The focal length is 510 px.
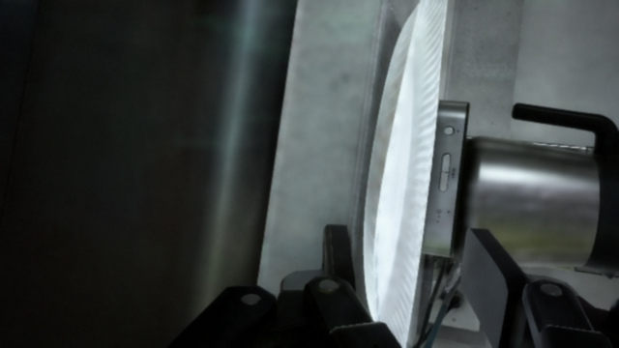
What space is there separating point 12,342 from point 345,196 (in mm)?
186

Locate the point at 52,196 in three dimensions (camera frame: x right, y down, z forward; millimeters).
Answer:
(-128, 11, 254)

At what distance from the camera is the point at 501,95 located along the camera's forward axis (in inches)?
31.08

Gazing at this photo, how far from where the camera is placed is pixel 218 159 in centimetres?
23.2

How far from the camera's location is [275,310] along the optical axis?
116mm

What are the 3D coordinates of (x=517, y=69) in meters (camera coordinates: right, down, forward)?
(0.331, -0.167, 0.807)

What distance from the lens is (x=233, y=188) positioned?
0.228 metres

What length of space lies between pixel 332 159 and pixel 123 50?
0.128 m

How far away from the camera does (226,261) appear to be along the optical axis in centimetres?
22.5

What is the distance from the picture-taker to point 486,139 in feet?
1.908

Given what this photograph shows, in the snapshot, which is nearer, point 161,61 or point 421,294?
point 161,61

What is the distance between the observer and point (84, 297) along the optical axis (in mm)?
243

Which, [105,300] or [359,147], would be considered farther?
[105,300]

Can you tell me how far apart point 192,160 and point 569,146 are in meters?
0.589

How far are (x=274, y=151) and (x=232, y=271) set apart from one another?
0.056m

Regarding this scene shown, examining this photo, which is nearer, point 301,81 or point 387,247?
point 301,81

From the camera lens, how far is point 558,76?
78.9cm
